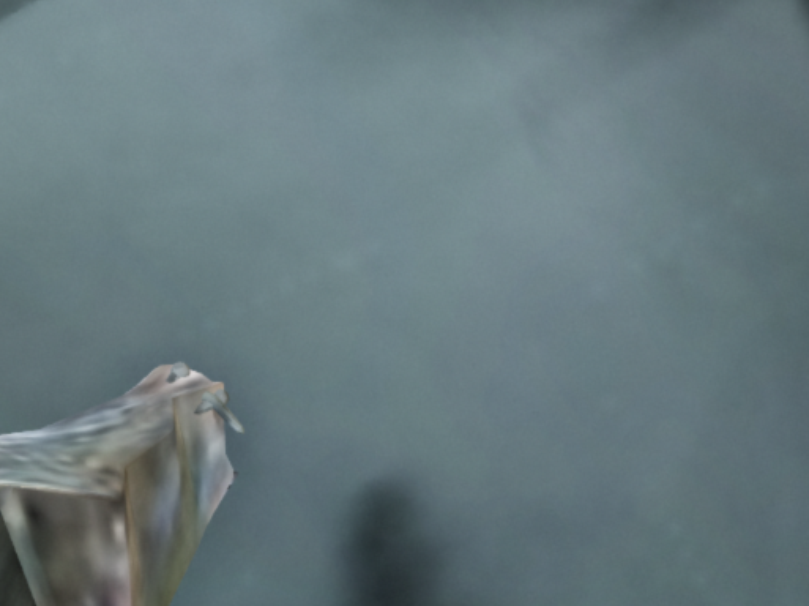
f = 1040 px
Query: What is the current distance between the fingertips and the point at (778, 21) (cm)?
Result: 5.7 cm.
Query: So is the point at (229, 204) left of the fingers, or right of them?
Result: Left.
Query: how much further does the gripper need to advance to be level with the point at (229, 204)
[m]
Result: 0.036 m.
